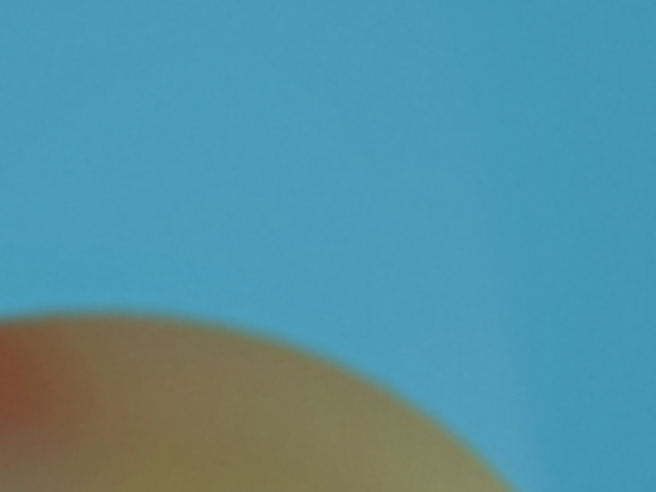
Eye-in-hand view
Q1. Range to the spot at pixel <268, 195>?
A1. 7.8 cm or so.

Q2. Let me know the depth of the spot at pixel <145, 132>.
A2. I'd estimate 7.6 cm.

Q3. How far is the spot at pixel <485, 240> from me, looking through this camera?
A3. I'd say 7.1 cm.

